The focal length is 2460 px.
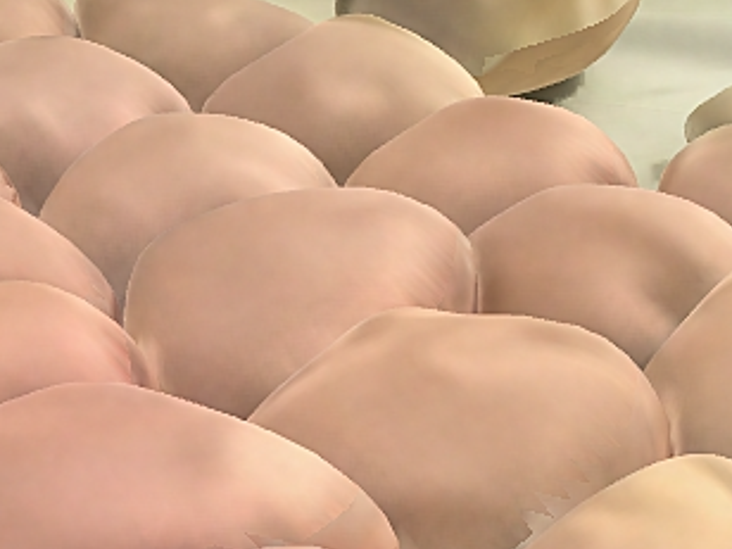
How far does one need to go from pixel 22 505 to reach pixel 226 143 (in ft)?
0.233

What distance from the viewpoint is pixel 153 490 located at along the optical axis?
162 mm

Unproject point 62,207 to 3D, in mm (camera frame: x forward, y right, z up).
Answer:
(226, -28, 6)

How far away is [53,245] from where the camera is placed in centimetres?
20.9

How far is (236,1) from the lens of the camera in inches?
10.71

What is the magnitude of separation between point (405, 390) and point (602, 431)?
0.049 feet

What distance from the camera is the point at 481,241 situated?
21.5cm

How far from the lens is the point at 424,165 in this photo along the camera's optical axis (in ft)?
0.754

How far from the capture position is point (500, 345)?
0.598 ft

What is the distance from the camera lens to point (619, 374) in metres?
0.187

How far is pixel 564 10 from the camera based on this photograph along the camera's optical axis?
0.967ft

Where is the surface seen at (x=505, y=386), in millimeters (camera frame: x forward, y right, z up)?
(179, 10, -8)

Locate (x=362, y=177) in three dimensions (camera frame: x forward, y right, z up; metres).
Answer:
(0.235, 0.000, 0.009)

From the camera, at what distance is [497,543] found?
0.176 meters

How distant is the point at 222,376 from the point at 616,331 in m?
0.033
